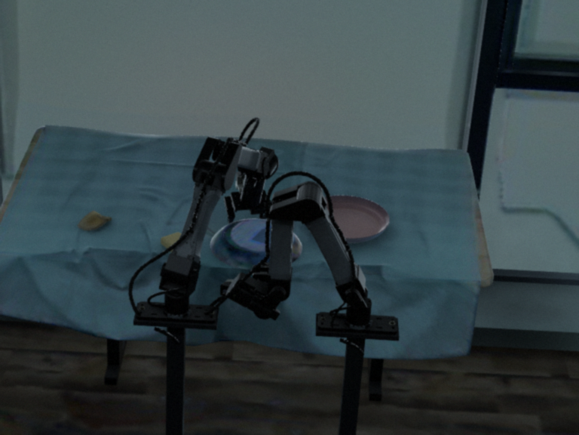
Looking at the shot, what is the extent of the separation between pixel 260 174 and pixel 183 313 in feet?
1.582

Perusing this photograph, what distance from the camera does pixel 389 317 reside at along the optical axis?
3325 mm

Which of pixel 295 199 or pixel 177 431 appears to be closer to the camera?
pixel 295 199

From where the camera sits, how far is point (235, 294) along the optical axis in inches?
128.07

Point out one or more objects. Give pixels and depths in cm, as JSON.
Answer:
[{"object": "tan brown block", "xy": [90, 223], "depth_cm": 365.1}]

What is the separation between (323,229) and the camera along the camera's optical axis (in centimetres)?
314.3

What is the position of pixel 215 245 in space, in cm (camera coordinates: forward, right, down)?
(357.3, -20.2, 7.8)

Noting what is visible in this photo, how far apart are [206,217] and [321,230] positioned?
12.42 inches

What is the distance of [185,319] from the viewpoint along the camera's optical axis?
326.9 cm

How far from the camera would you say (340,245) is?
317.4cm

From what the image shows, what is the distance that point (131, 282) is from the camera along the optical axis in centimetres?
324.8

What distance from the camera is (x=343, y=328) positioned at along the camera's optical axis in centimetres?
327.0

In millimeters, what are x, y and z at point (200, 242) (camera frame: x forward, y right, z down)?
(3271, -225, 64)

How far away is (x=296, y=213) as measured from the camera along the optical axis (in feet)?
10.191

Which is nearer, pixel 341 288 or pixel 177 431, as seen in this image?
pixel 341 288

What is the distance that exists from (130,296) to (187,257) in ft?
0.562

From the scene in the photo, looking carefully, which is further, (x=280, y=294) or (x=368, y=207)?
(x=368, y=207)

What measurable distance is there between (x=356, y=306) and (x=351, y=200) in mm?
661
